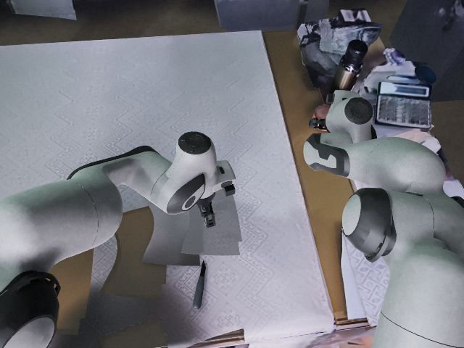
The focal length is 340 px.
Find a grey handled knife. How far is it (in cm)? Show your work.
Pixel: (196, 296)
Endpoints: (196, 309), (204, 261)
Size in the image = sqrt((204 - 196)**2 + (309 - 261)**2) = 49 px
Real size ~ 12.7 cm
Depth = focal length * real size / size in the image = 340 * 12.7 / 49 = 88.1 cm
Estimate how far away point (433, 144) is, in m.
1.196
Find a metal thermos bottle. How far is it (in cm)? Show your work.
Pixel: (341, 80)
Endpoints: (335, 74), (355, 83)
Size in the image = sqrt((355 - 335)**2 + (83 - 74)**2) = 22 px
Real size ~ 7.7 cm
Depth = focal length * real size / size in the image = 340 * 7.7 / 22 = 119.0 cm
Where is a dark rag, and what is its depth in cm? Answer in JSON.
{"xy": [315, 80], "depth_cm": 132.1}
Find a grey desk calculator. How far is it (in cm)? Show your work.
Pixel: (412, 99)
Endpoints: (375, 105), (431, 108)
Size in the image = sqrt((431 - 375)**2 + (108 - 105)**2) = 56 px
Real size ~ 17.7 cm
Depth = focal length * real size / size in the image = 340 * 17.7 / 56 = 107.5 cm
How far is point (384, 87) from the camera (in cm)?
118.0
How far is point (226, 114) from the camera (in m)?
1.239
